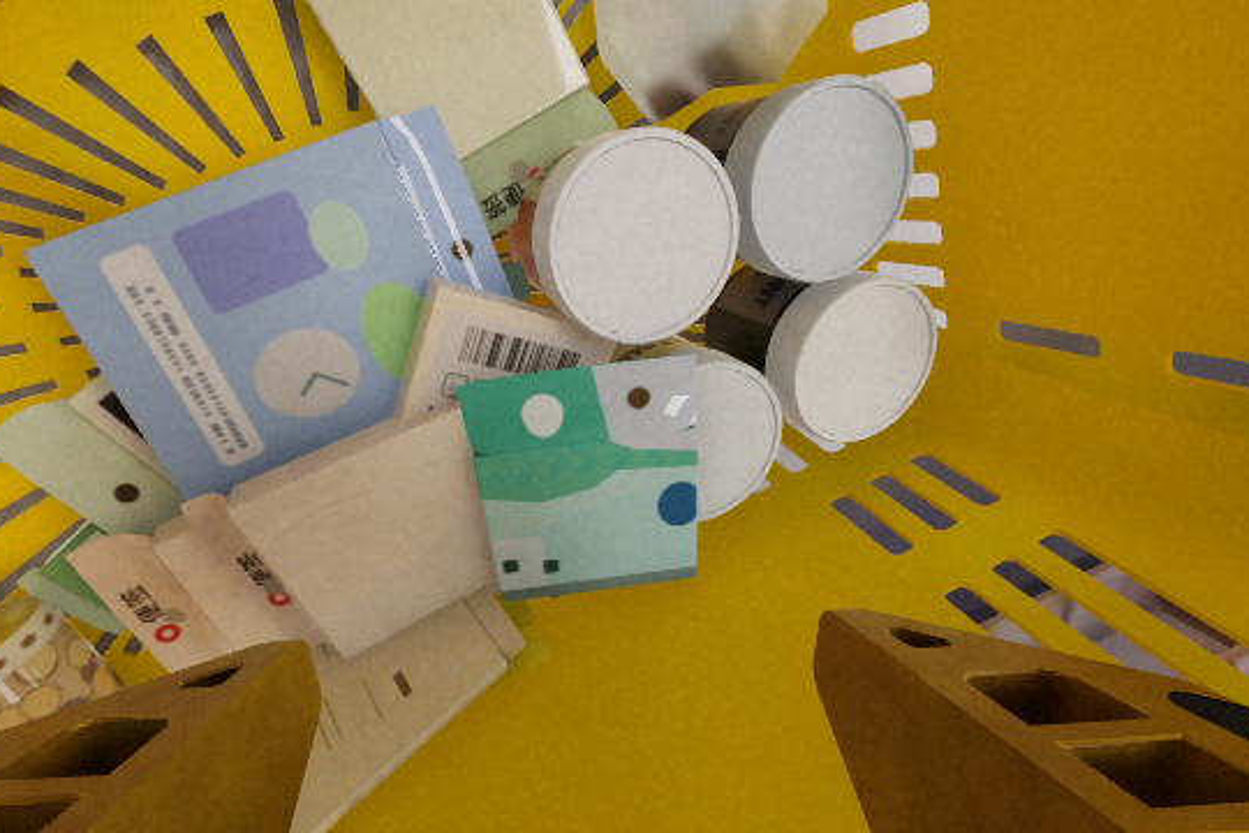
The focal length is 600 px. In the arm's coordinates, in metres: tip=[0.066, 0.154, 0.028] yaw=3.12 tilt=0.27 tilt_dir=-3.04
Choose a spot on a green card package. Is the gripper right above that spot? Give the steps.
Green card package: pixel (590, 482)
Spot straight below the gripper: (470, 431)
Offset right in the picture ≈ 0.030 m
Offset up in the picture ≈ -0.016 m
Picture right, in the arm's axes = (cos(yaw), sin(yaw)) = (cos(3.12), sin(3.12)) = (-1.000, 0.022)
Picture up, in the arm's axes = (-sin(yaw), cos(yaw)) = (-0.022, -1.000)
Move = offset right × picture right + offset up × picture up = 0.030 × (-1.000, 0.022) + (-0.016) × (-0.022, -1.000) = (-0.030, 0.017) m
Target = tip + move = (0.066, 0.154) + (-0.030, 0.017) = (0.036, 0.171) m
Length of the move = √((-0.030)² + 0.017²) = 0.034 m
Lined up (within 0.02 m)? 0.034 ≥ 0.02, so no
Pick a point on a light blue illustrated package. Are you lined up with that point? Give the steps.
Light blue illustrated package: pixel (223, 389)
Spot straight below the gripper: (470, 431)
Offset right in the picture ≈ -0.062 m
Offset up in the picture ≈ 0.014 m
Picture right, in the arm's axes = (cos(yaw), sin(yaw)) = (cos(3.12), sin(3.12)) = (-1.000, 0.022)
Picture up, in the arm's axes = (-sin(yaw), cos(yaw)) = (-0.022, -1.000)
Move = offset right × picture right + offset up × picture up = -0.062 × (-1.000, 0.022) + 0.014 × (-0.022, -1.000) = (0.062, -0.015) m
Target = tip + move = (0.066, 0.154) + (0.062, -0.015) = (0.128, 0.139) m
Length of the move = √(0.062² + (-0.015)²) = 0.064 m
Lined up (within 0.02 m)? 0.064 ≥ 0.02, so no
